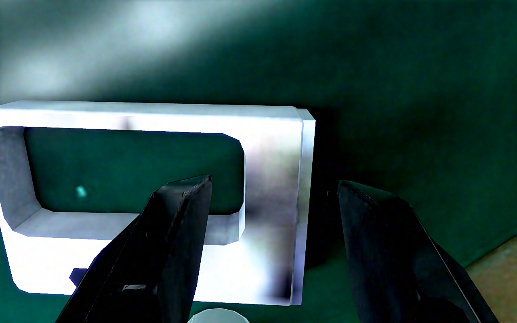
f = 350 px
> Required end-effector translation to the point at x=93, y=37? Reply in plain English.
5.9 centimeters to the left, 3.8 centimeters up and 2.5 centimeters forward, relative to the hand.
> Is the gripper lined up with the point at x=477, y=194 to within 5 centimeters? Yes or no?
No.
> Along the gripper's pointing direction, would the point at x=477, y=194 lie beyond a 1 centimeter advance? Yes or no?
Yes.
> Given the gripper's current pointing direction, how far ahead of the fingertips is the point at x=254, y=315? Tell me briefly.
Roughly 0.7 centimeters.
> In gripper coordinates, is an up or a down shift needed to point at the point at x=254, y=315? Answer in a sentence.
In the tool frame, the vertical direction toward the point at x=254, y=315 is down.
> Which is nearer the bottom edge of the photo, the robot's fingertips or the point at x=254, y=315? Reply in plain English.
The point at x=254, y=315 is nearer the bottom of the photo than the robot's fingertips.
